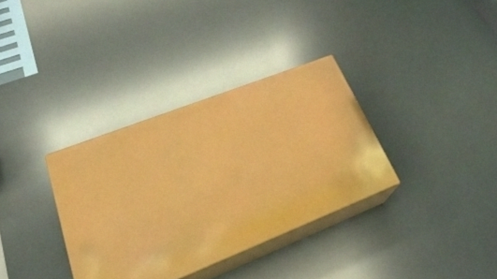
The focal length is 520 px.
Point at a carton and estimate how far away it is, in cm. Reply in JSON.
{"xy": [168, 198], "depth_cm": 27.8}
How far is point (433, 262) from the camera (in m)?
0.313
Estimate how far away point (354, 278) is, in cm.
30.7
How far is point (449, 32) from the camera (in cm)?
39.2
